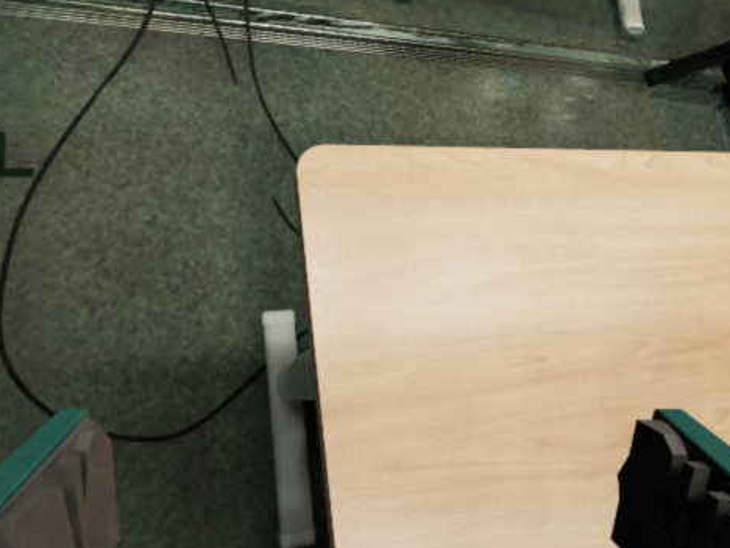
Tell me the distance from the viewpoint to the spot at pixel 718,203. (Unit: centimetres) 46.3cm.
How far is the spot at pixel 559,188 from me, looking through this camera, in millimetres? 414mm.
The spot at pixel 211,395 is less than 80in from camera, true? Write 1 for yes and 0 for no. 1
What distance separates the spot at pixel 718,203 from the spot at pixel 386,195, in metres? 0.331m.
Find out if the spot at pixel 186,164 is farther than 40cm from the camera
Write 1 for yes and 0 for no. 1
